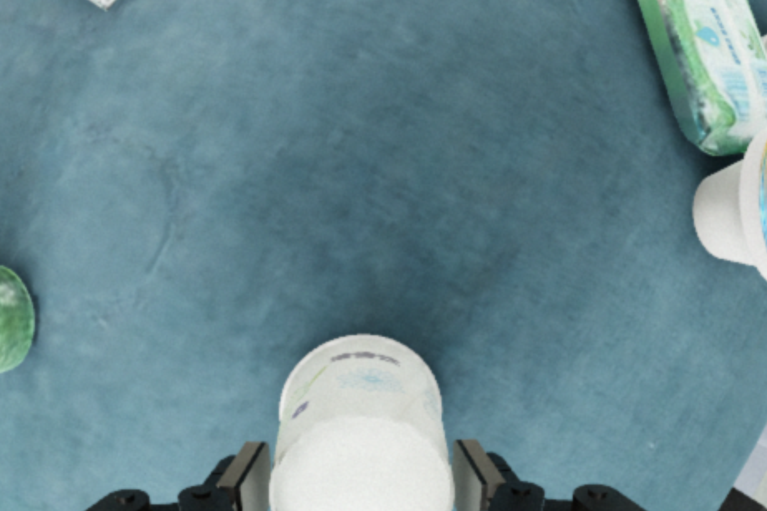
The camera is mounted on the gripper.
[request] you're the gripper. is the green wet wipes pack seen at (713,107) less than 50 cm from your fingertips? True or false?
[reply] true
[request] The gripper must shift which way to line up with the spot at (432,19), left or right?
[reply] right
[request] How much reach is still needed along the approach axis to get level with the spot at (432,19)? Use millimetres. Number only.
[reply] 62
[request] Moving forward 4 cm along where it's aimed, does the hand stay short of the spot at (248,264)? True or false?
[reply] true
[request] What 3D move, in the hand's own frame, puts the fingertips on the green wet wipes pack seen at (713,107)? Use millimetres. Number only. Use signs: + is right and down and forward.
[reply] 169, -148, 35
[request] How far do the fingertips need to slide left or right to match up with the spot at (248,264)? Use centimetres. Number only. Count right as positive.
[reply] -5.0
